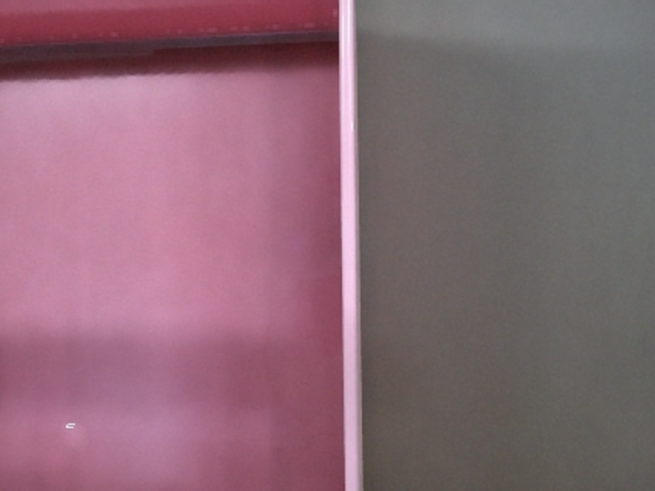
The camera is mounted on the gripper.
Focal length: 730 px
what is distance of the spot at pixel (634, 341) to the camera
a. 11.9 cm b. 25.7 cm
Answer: b. 25.7 cm
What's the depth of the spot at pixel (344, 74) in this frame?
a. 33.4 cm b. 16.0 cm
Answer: b. 16.0 cm
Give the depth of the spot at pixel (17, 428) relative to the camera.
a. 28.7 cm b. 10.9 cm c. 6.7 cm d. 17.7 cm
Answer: a. 28.7 cm
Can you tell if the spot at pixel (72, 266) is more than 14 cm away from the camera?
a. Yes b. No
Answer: a. Yes
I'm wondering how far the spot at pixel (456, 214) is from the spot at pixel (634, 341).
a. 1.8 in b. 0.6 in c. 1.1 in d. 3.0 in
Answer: d. 3.0 in
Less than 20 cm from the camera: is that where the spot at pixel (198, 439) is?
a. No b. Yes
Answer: a. No
